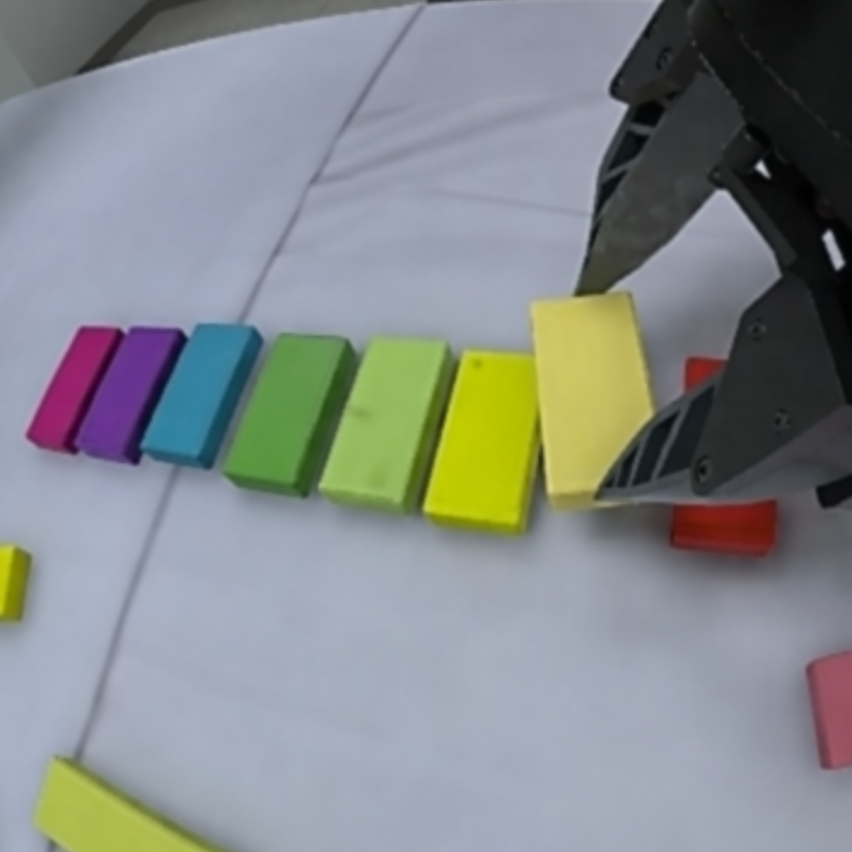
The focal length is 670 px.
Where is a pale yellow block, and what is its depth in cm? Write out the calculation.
Location: (597, 380)
Edges: (538, 405), (651, 395)
Size in pixels = sqrt((651 - 538)^2 + (405 - 395)^2) = 113 px
Real size ≈ 2.9 cm
Depth = focal length * real size / size in pixels = 670 * 2.9 / 113 = 17.2 cm
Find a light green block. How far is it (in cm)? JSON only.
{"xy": [389, 464], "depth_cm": 20.9}
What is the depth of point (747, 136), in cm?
8.1
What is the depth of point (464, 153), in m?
0.301
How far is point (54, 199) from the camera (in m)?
0.364
